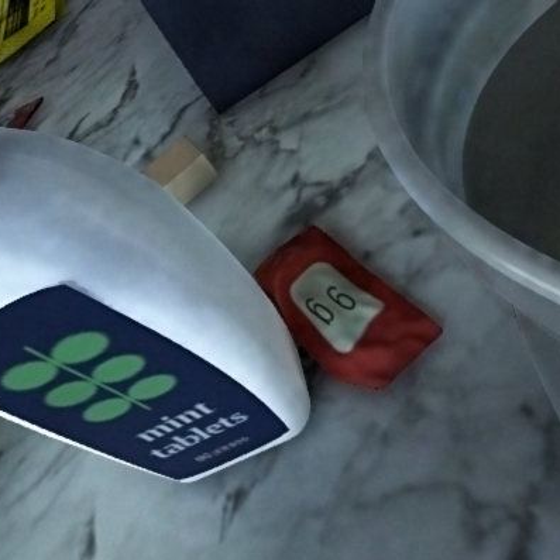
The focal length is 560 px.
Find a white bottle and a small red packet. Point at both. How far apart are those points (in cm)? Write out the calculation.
White bottle: at (38, 343), depth ≈ 11.4 cm
Small red packet: at (344, 299), depth ≈ 19.5 cm
Offset across the image ≈ 6.8 cm
Depth offset = 19.5 − 11.4 = 8.1 cm
Distance = √(offset across the image² + depth offset²) = √(6.8² + 8.1²) = 10.6 cm
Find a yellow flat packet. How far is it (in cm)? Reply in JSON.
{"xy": [24, 23], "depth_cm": 48.9}
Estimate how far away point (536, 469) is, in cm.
15.2
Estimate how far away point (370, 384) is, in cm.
17.9
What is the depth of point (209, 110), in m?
0.305
